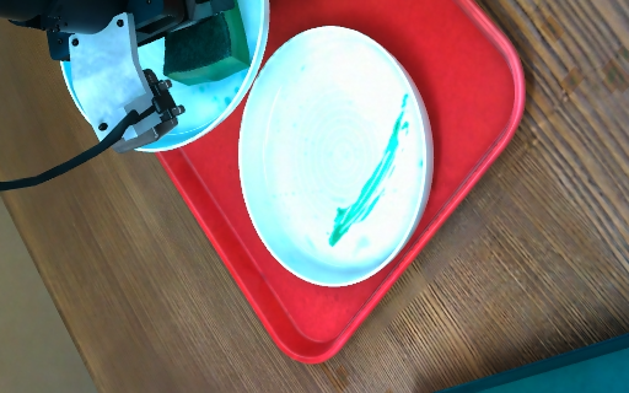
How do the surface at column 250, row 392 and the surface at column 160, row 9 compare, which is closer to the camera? surface at column 160, row 9
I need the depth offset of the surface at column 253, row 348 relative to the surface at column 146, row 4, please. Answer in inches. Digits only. 8.9
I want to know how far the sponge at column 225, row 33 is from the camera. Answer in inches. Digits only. 28.9
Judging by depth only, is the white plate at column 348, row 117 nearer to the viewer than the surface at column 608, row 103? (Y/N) N
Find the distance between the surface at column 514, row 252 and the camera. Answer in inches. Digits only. 27.8
